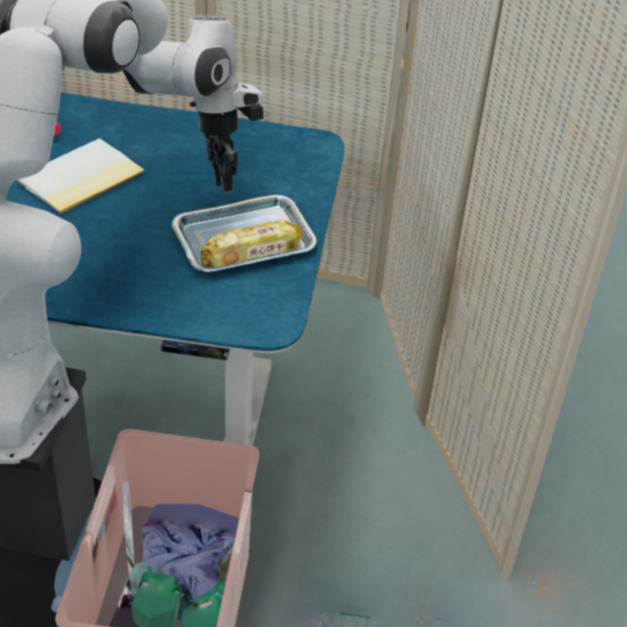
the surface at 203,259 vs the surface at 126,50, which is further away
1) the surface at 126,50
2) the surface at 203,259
2
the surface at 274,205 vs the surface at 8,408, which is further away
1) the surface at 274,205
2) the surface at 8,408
1
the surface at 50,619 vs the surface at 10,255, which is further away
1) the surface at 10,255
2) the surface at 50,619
2
